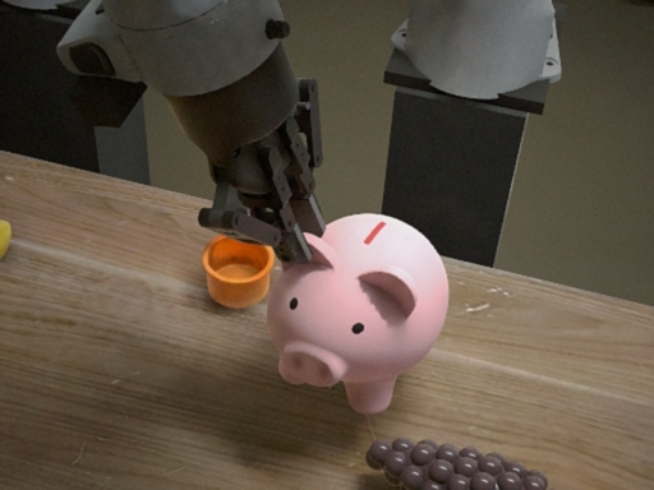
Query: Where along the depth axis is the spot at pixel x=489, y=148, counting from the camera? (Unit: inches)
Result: Estimated at 45.1in.
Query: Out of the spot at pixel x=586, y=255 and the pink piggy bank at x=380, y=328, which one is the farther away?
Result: Farther: the spot at pixel x=586, y=255
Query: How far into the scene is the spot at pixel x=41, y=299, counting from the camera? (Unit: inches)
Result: Looks like 34.9in.
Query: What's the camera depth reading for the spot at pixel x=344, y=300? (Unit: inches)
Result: Roughly 27.8in from the viewpoint.
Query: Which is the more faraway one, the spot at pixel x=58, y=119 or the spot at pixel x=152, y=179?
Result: That would be the spot at pixel x=152, y=179.
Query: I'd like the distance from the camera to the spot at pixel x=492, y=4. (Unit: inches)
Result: 41.2in.
